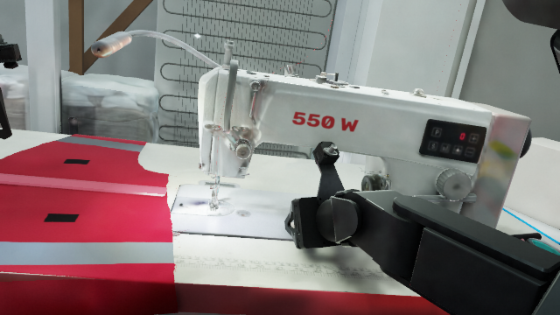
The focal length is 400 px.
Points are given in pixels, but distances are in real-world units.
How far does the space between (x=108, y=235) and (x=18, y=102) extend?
0.763 metres

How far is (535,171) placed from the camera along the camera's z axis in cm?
79.7

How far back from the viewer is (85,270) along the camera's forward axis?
1.472 feet

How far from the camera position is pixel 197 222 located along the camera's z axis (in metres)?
0.590

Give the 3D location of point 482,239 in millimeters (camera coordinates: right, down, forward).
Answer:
(170, 69, 333)

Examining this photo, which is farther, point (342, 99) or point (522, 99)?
point (522, 99)

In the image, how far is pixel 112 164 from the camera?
2.532 ft

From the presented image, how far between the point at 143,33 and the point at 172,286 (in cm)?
35.7

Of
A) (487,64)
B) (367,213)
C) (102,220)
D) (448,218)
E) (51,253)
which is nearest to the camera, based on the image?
(448,218)

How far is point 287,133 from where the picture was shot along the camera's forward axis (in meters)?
0.577

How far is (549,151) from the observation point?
77.4 centimetres

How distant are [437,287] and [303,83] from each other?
1.080 ft

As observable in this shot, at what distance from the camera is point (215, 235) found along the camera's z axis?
22.35 inches

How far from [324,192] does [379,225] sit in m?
0.131

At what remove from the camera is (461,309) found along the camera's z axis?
339 millimetres

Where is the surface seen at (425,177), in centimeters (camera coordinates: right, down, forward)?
(22.3, 3.0, 60.7)

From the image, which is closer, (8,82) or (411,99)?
(411,99)
